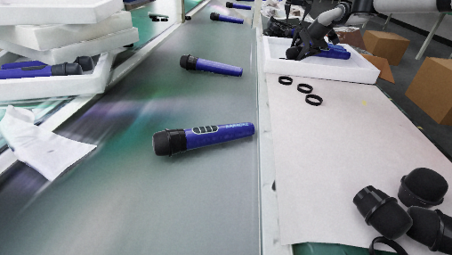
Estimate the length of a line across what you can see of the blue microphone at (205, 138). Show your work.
Actual size ~ 19.4 cm
Edges: (152, 143), (251, 135)
Size in pixels = sqrt((251 - 152)**2 + (143 - 135)**2) = 99 px
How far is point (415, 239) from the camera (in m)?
0.29
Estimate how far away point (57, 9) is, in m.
0.53
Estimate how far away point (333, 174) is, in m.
0.38
